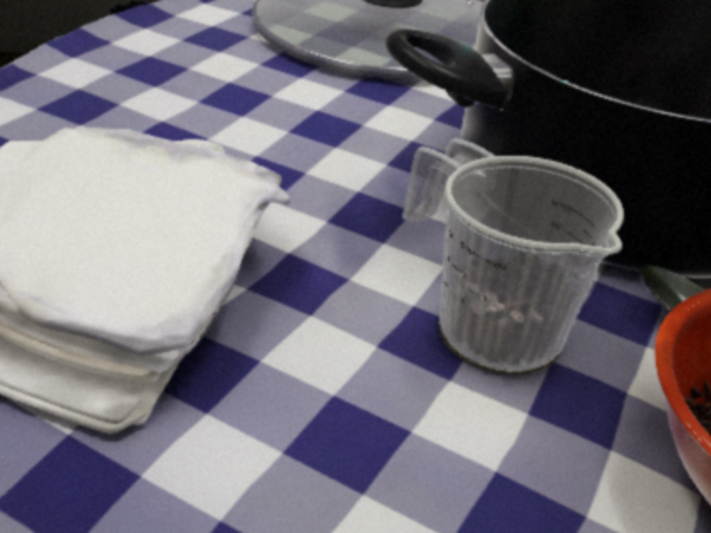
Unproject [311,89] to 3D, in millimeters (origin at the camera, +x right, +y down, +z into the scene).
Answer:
(-36, -141, 702)

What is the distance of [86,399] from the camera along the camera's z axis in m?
0.391

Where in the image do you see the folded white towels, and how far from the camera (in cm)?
[79,238], 43.7 cm

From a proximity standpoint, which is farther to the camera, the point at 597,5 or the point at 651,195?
the point at 597,5

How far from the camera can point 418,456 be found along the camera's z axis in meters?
0.396

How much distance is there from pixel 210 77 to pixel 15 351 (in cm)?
35.1

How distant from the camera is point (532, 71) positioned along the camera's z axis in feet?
1.640

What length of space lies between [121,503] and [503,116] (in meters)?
0.314

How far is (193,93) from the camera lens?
67.7cm

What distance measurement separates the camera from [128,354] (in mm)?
400

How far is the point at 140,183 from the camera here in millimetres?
489

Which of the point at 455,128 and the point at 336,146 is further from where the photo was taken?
the point at 455,128

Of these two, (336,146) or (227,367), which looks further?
(336,146)

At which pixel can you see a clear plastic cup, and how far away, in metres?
[529, 307], 0.415 metres

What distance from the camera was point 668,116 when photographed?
464 millimetres

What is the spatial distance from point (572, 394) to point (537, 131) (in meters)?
0.158

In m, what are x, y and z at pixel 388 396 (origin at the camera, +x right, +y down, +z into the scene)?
(0.016, 0.063, 0.426)

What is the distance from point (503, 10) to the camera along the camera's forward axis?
62.3cm

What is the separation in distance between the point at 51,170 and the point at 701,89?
1.587 ft
